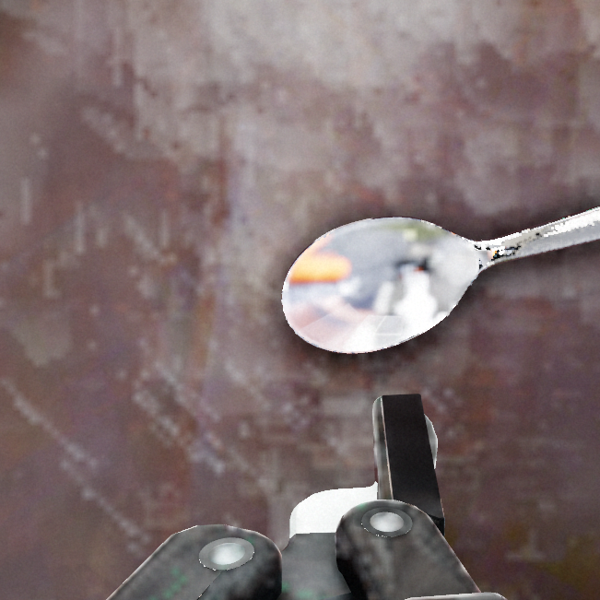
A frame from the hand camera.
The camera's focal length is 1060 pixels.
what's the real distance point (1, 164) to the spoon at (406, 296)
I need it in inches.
4.0
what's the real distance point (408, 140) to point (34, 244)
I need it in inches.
3.7
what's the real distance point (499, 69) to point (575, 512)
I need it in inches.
4.3
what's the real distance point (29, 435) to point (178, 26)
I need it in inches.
4.1
